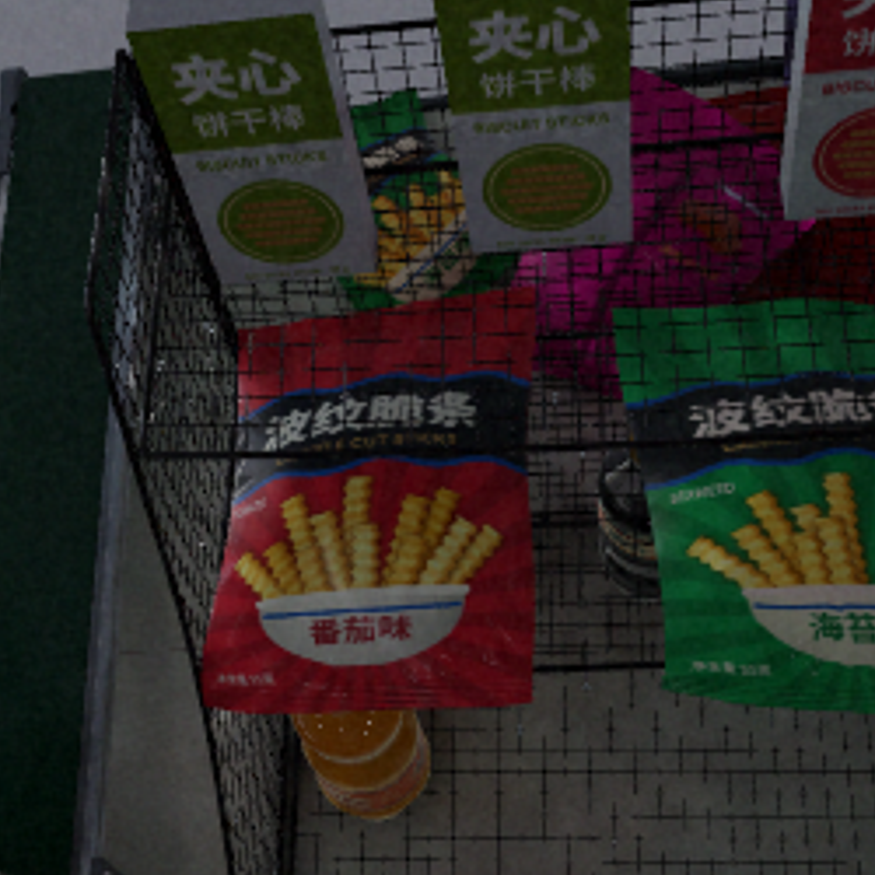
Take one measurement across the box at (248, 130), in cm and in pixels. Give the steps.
Actual span ≈ 6.6 cm
Opposite edges: (168, 149), (346, 107)
Span in the image = sqrt((346 - 168)^2 + (149 - 107)^2) = 183 px
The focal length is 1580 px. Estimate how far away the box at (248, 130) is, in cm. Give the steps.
Distance from the camera = focal length * actual span / span in the image = 1580 * 6.6 / 183 = 57.0 cm
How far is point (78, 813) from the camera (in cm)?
83.7
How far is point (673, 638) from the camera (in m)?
0.655
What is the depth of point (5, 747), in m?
0.860
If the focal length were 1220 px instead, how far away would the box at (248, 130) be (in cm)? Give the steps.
Distance from the camera = focal length * actual span / span in the image = 1220 * 6.6 / 183 = 44.0 cm
